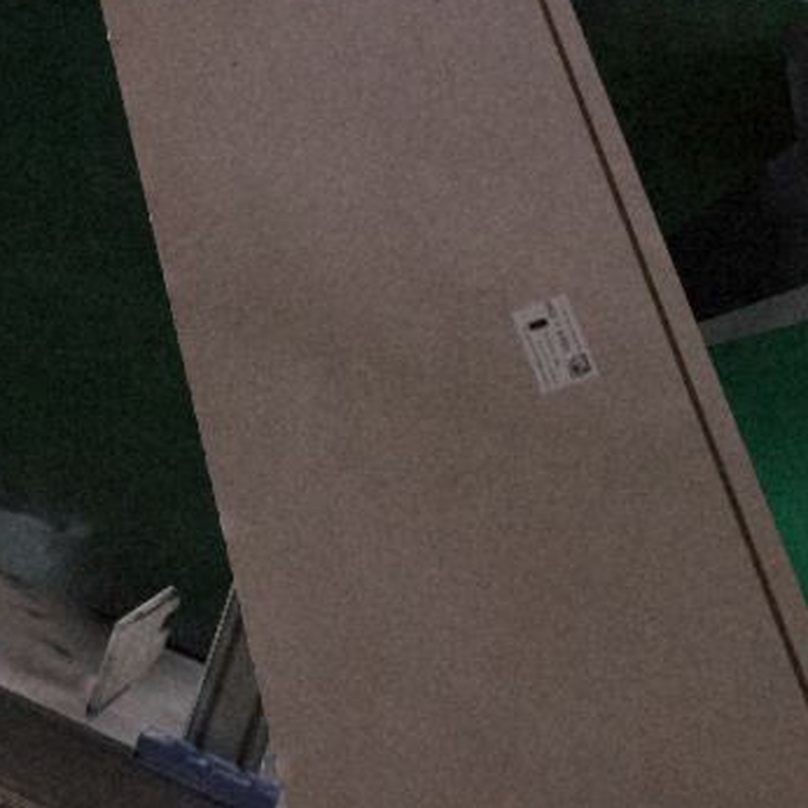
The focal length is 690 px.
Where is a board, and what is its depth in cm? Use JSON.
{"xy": [620, 785], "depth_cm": 42.4}
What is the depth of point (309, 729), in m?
0.45
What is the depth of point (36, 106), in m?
1.66
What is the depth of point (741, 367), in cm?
133.9
